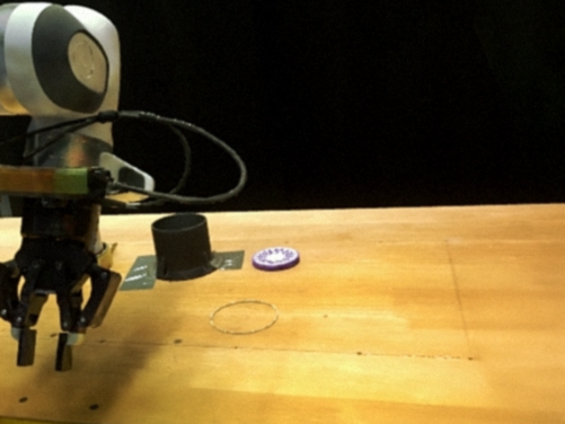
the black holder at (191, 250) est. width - 7.9 cm
